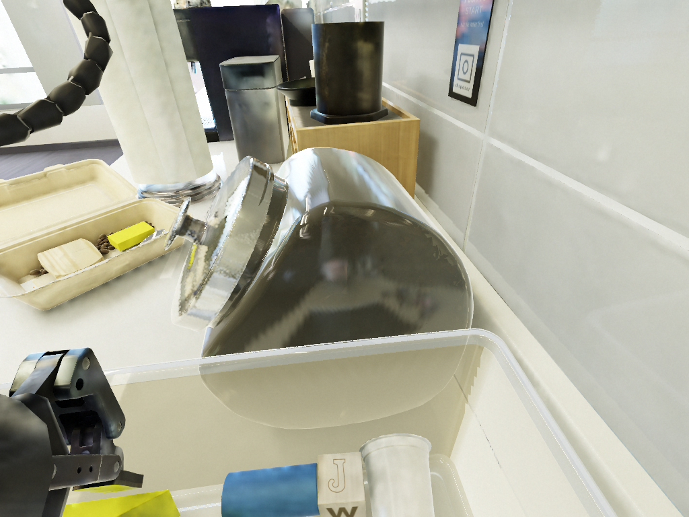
Question: is the point at (126, 273) closer than 19 cm to the camera
True or false?
Answer: False.

Question: camera distance: the flat yellow block seen at (128, 237) less than the black holder seen at (357, 62)? True or false?
Answer: False.

Question: what is distance of the white cup seen at (401, 497) to the camera
Answer: 20.2 cm.

Question: For the log: distance between the letter block seen at (342, 467) and the black holder seen at (357, 62)?
Answer: 32.0 cm.

Question: Which of these is closer to the viewer: the point at (293, 500) or the point at (62, 330)?
Answer: The point at (293, 500).

Question: Along the viewing direction, how far away is the point at (292, 484)?
Answer: 21.5 cm.

Question: For this image, determine the depth of the letter block seen at (342, 467).
Answer: 22.4 cm.

